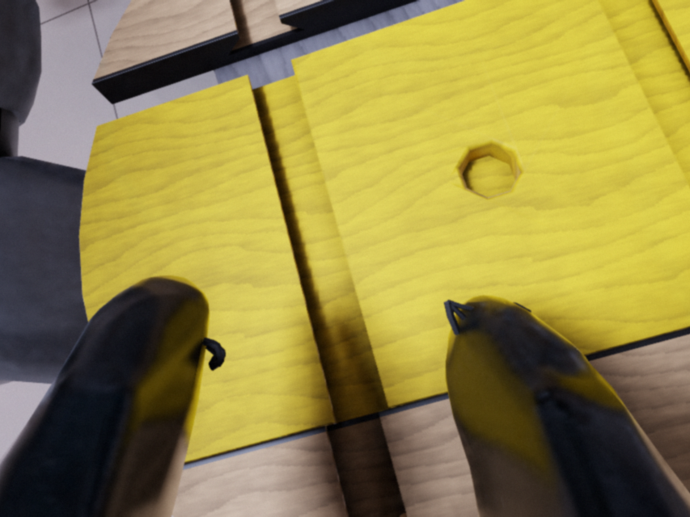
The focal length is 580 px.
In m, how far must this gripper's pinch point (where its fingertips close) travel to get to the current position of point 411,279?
0.041

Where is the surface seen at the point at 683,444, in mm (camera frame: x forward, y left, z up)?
(111, -63, -35)

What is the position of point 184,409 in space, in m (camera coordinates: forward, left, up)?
(0.070, 0.020, -0.018)

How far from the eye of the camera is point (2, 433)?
0.916 meters

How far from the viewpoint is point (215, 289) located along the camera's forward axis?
132mm

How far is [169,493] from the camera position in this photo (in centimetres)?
6.7

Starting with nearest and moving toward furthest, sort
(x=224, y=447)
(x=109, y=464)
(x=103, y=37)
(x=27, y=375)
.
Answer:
1. (x=109, y=464)
2. (x=224, y=447)
3. (x=27, y=375)
4. (x=103, y=37)

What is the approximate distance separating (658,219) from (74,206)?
21.2cm

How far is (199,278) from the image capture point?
13.4 centimetres

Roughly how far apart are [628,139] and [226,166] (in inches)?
3.57

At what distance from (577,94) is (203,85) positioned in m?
0.988

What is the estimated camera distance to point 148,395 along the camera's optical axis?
0.198ft

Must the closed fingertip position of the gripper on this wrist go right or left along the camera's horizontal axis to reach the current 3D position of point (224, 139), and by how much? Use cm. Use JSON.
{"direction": "left", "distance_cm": 2.7}

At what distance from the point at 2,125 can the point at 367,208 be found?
20.8 centimetres

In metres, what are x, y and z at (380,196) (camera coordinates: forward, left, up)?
(0.133, -0.008, 0.014)

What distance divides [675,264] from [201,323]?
0.096 metres

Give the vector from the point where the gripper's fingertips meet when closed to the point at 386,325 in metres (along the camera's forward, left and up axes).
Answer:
(0.035, -0.011, -0.005)

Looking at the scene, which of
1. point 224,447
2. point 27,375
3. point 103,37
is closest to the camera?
point 224,447

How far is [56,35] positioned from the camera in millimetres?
1109

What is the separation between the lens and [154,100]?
3.403 feet

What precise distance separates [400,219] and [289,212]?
29 mm

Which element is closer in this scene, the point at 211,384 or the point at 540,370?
the point at 540,370

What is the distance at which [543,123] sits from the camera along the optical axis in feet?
0.432

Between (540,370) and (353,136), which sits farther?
(353,136)

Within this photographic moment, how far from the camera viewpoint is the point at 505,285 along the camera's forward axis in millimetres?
123

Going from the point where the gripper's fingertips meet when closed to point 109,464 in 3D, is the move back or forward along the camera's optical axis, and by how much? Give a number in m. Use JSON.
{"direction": "back", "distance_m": 0.038}

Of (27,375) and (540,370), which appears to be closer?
(540,370)
